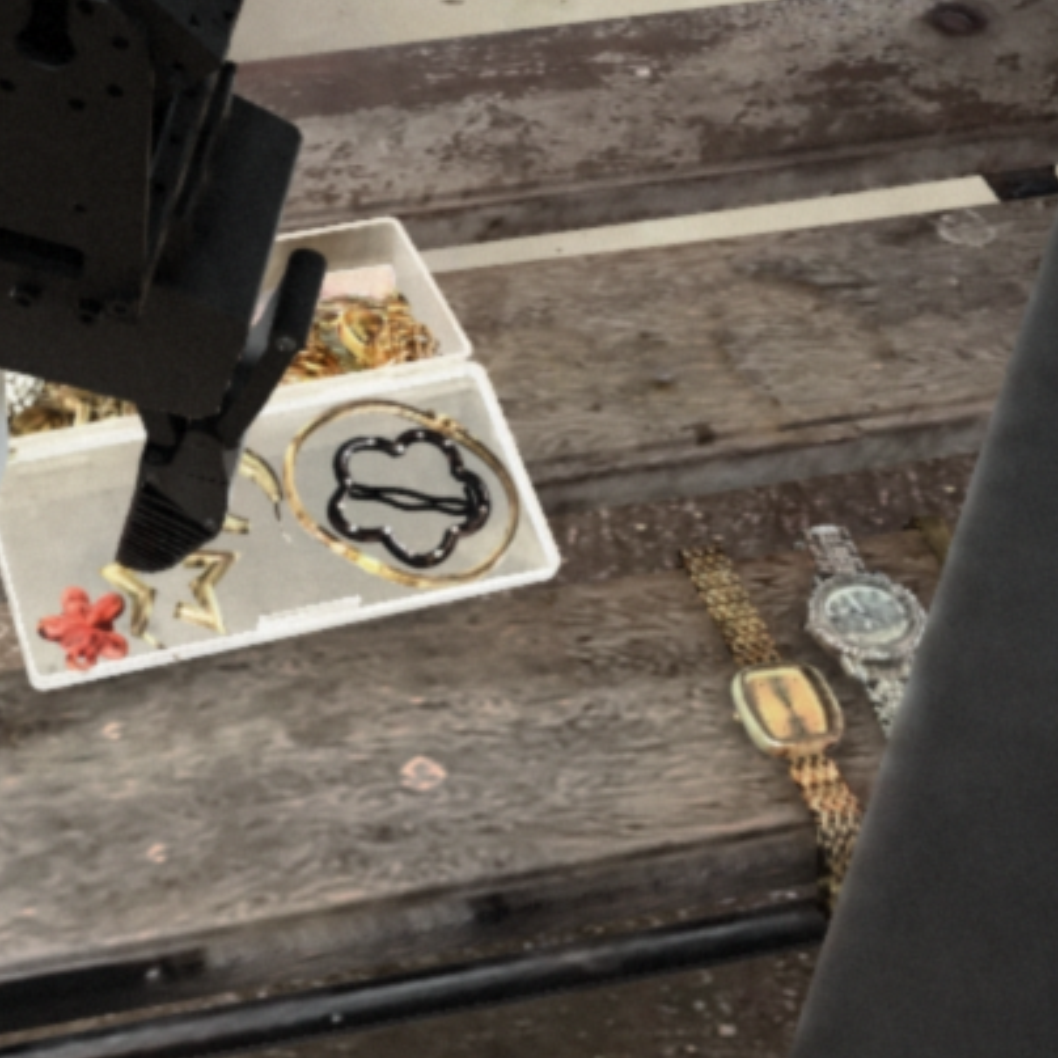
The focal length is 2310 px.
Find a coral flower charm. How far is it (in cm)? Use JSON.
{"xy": [79, 627], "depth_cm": 62.3}
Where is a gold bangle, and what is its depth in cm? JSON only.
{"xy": [436, 422], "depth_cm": 67.4}
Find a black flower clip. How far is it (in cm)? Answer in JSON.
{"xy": [352, 446], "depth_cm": 66.6}
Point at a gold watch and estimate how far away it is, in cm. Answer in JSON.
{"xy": [773, 708], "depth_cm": 62.0}
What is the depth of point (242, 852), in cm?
58.4
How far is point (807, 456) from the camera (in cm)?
71.7
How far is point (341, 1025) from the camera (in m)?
0.579
